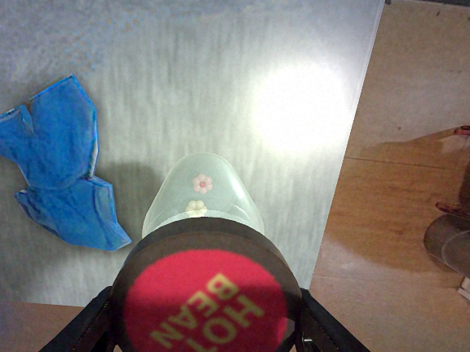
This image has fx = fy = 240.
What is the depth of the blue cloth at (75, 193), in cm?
21.7
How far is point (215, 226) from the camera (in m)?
0.080
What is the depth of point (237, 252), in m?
0.077
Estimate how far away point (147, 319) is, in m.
0.085
